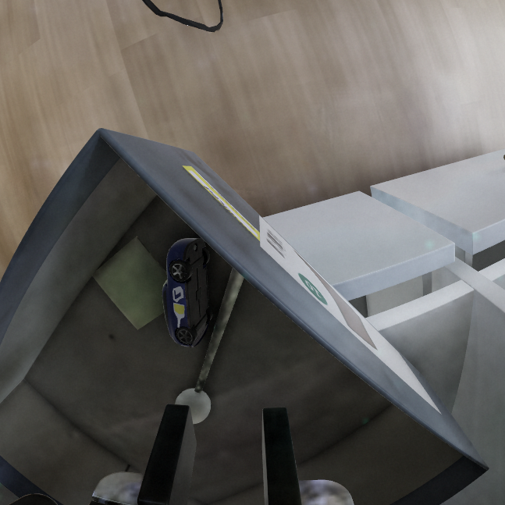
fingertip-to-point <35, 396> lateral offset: 0.221m left
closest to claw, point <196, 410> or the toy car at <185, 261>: the toy car at <185, 261>
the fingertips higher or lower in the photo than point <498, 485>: higher
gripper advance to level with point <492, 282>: 0.112m
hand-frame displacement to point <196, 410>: 0.038m left, 0.116m down, 0.118m forward
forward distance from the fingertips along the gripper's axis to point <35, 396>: 0.119m
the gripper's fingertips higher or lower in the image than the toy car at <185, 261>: lower
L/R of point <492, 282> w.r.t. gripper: right
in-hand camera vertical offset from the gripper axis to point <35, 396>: 0.144m down
